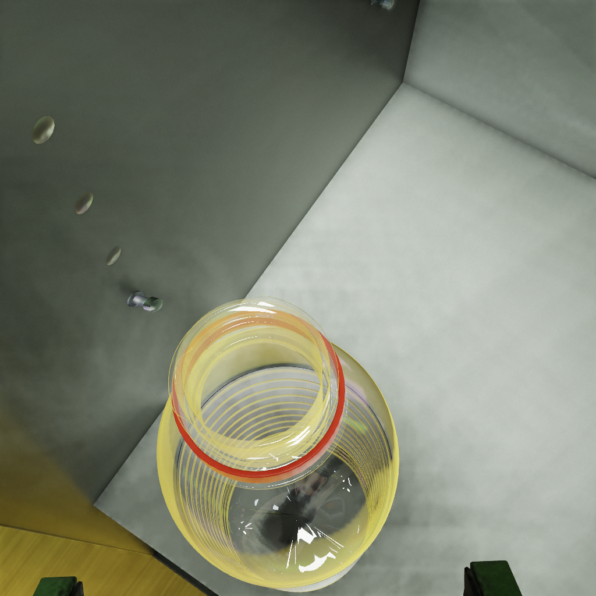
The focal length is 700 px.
The clear bottle @ 260,386 is how far from the camera? Answer: About 0.231 m.
Say the move that gets the fingers lined up with pixel 253,284. Answer: You'd go 0.013 m left and 0.009 m up.
How far does the arm still need to advance before the fingertips are even with pixel 400,261? Answer: Roughly 0.229 m.
Please say distance from gripper finger tip until pixel 391,261. Answer: 0.237 m, roughly.
fingertips to pixel 253,284, forward component along the tool axis only? Answer: 0.220 m ahead.
Right or left: which way to slide the gripper toward pixel 400,261? Answer: Easy: right.
How far left or right should I steer the arm to line up with the clear bottle @ 260,386? Answer: It's 0.005 m left.
